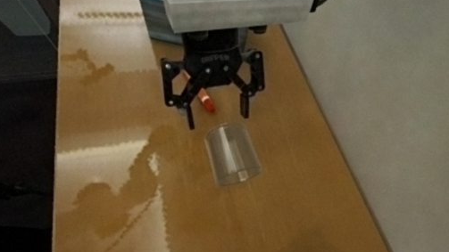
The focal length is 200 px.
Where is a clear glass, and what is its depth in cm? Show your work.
Pixel: (231, 169)
Endpoints: (209, 161), (252, 144)
Apparent size = √((252 − 209)² + (161 − 144)²) = 46 px
True size ≈ 7.6 cm
Depth = focal length × true size / apparent size = 200 × 7.6 / 46 = 33.0 cm
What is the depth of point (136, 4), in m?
0.512
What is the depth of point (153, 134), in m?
0.388
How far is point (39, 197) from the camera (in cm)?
101.6
